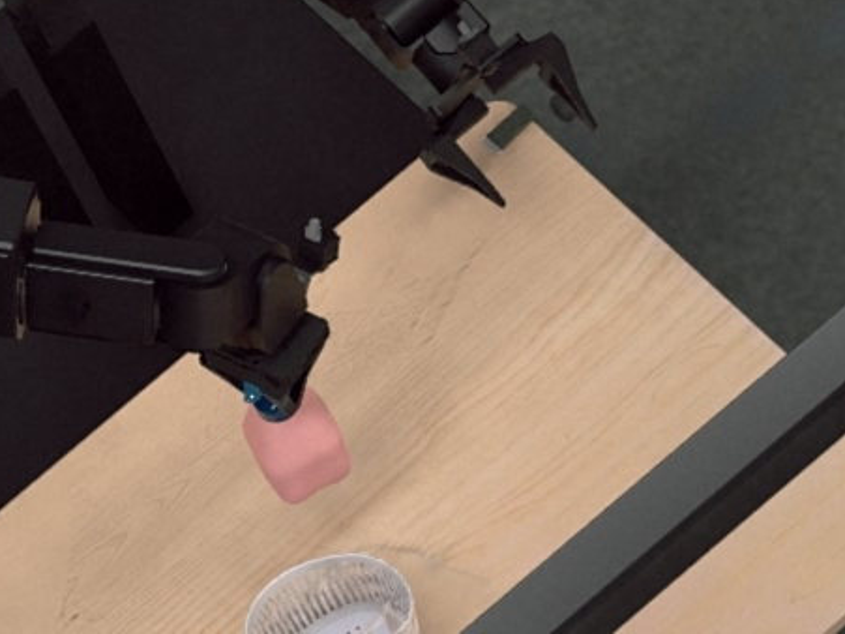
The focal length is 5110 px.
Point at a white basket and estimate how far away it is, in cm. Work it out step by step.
Position in the image: (373, 616)
Edge pixels: (258, 593), (411, 593)
Apparent size = 411 - 258 = 153 px
Physical size ~ 12.6 cm
Distance from the camera = focal length * physical size / apparent size = 5110 * 12.6 / 153 = 420.8 cm
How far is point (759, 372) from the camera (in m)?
4.289
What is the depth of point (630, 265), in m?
4.376
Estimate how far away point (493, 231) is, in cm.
443.0
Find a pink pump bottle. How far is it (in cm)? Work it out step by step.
Position in the image: (306, 467)
Edge pixels: (252, 452), (331, 412)
Apparent size = sqrt((331 - 252)**2 + (452 - 412)**2) = 89 px
Physical size ~ 7.1 cm
Distance from the camera = focal length * physical size / apparent size = 5110 * 7.1 / 89 = 407.7 cm
